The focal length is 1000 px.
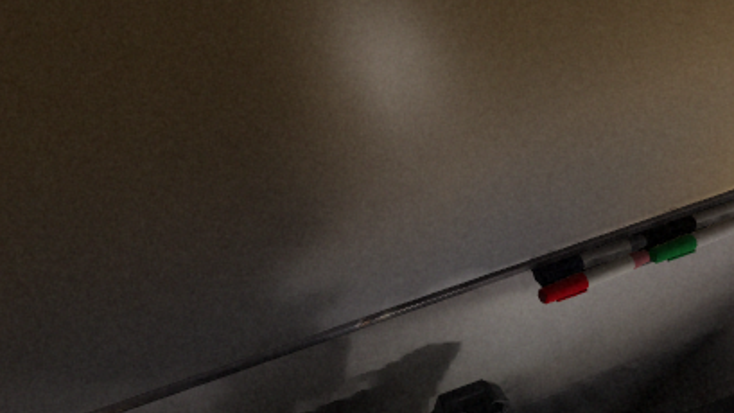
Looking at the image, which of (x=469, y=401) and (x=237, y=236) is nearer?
(x=237, y=236)

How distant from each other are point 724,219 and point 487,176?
0.397 m

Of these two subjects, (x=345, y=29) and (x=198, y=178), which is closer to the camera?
(x=345, y=29)

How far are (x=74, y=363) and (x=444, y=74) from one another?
35.7 centimetres

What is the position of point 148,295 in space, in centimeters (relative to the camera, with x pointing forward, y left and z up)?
(71.4, 15.7, -6.4)

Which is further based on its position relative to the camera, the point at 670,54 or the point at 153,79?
the point at 670,54

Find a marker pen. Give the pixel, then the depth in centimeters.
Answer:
(686, 248), 103.1 centimeters

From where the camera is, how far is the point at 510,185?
0.826 meters

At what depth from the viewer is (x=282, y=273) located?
2.557 feet

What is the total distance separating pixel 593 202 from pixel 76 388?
486 millimetres

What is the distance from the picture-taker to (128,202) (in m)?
0.606

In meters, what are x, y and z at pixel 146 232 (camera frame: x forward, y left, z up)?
(0.643, 0.143, -0.017)

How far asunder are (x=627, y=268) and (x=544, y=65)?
384 millimetres

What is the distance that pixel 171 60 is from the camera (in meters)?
0.515

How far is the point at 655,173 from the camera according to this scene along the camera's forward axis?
0.942 metres

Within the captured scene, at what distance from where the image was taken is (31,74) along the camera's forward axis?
479 mm

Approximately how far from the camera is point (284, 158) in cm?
64.2

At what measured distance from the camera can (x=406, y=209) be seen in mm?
779
